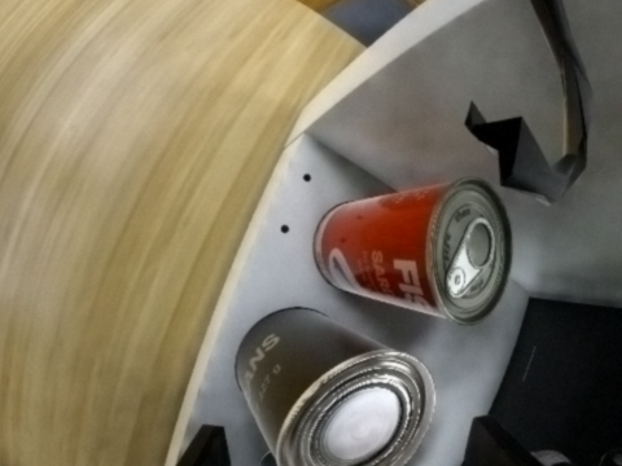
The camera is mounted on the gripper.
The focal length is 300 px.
camera to the silver topped can located at (289, 366) distance pls
In cm, please. Tell me briefly.
9.8 cm.
Guess how far the point at (302, 401) is from the lens. In cm, please. Tell me briefly.
Its depth is about 7.7 cm.
How far apart are the silver topped can located at (289, 366) and the point at (302, 401) in real space, point to point? In cm, please. Tell me briefly.
The distance is about 2.1 cm.
Estimate the camera's range to the point at (276, 263). In cm, please. Tell me briefly.
Maybe 15.5 cm.
how far apart the point at (154, 86) and the point at (147, 354)
In cm, please. Tell me briefly.
I get 17.6 cm.
Estimate how far from the lens the point at (153, 449) is. In cm, please. Tell me briefly.
Approximately 15.3 cm.
What's the z-distance of the point at (148, 284) from the camera? In cm, please. Tell me briefly.
16.3 cm or so.
which of the point at (417, 45) and the point at (154, 86) does the camera see from farther away
Tell me briefly.
I think the point at (154, 86).
